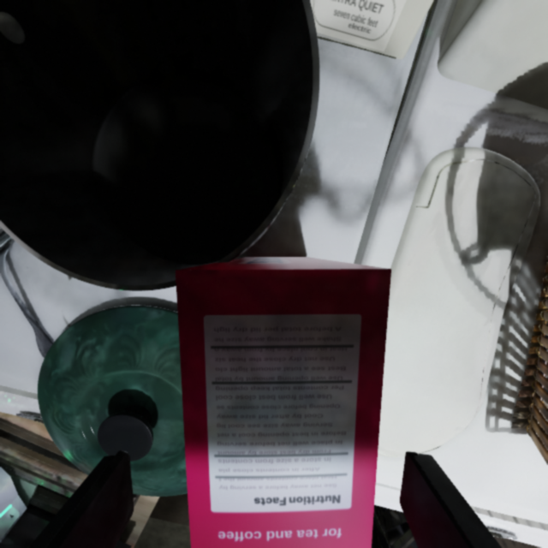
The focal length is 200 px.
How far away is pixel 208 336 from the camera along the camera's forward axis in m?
0.061

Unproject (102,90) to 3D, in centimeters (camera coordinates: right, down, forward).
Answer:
(-14.4, -15.4, 16.5)

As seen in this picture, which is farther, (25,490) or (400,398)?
(25,490)

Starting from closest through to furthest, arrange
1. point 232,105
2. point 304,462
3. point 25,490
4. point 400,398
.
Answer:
point 304,462 → point 232,105 → point 400,398 → point 25,490

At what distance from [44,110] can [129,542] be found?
775 mm

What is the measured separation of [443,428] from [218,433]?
26.5cm

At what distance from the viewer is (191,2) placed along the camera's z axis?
125 millimetres

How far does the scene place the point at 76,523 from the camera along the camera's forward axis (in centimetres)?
4.4

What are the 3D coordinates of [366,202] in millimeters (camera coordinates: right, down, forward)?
(93, -72, 199)

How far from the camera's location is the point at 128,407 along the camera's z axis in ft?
0.672

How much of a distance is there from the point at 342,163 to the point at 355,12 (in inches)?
4.40

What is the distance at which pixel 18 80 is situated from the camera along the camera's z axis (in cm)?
12.4

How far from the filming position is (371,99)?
0.187 meters

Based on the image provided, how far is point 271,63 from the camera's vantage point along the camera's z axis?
0.126 meters

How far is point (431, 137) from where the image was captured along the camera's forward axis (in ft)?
0.605

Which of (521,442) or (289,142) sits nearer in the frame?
(289,142)

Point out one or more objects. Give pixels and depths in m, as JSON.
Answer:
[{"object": "fork", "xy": [39, 334], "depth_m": 0.215}, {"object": "pink box", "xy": [258, 326], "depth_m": 0.061}]

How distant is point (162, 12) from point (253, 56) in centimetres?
6.6
